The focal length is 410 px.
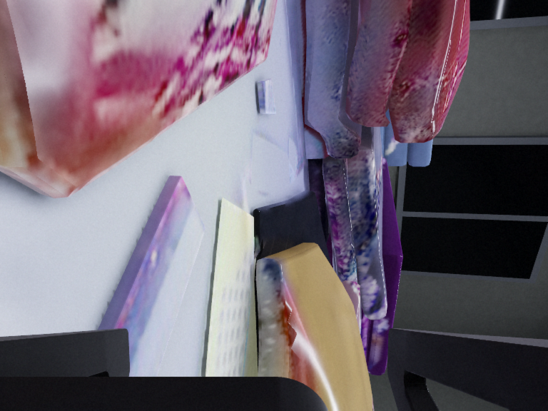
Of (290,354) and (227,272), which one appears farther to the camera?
(290,354)

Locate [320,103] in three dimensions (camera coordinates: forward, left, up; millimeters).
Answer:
(528, -59, 131)

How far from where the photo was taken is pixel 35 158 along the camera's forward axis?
10.5cm

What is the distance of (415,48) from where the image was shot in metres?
0.47

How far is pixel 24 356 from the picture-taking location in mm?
72

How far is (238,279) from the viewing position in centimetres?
30.5

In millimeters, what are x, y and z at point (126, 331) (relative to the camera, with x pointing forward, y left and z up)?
(117, 42, -36)

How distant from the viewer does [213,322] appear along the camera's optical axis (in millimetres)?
257

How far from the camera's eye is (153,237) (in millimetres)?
176

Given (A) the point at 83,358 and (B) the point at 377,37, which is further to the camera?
(B) the point at 377,37

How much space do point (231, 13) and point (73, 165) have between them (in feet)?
0.43

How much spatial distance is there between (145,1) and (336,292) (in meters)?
0.39

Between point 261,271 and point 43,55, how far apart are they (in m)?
0.25

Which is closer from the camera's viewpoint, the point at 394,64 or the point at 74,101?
the point at 74,101

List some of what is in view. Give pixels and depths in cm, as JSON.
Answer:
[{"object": "small rectangular block", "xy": [267, 87], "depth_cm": 34.9}, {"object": "bagged patterned garment", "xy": [342, 261], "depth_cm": 65.9}, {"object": "mottled red packet", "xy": [380, 53], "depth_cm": 46.9}, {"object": "yellow sticker sheet", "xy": [232, 264], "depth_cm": 29.1}, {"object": "thin rectangular block", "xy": [136, 310], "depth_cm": 16.4}]

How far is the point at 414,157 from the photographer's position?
39.21 inches

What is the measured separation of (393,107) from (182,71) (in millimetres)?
398

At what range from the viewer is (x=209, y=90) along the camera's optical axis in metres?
0.21
